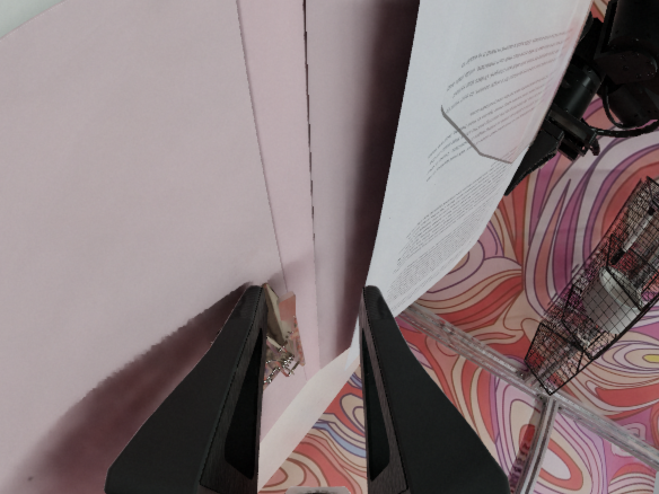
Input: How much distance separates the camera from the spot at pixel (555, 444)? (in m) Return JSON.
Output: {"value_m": 0.627}
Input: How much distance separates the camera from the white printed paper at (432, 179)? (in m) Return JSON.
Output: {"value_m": 0.162}
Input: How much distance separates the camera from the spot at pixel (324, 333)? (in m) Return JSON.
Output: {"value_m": 0.234}
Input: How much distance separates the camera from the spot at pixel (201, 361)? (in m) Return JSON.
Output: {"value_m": 0.080}
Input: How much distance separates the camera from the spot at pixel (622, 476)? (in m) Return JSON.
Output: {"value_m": 0.559}
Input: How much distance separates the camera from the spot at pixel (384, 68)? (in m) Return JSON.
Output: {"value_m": 0.095}
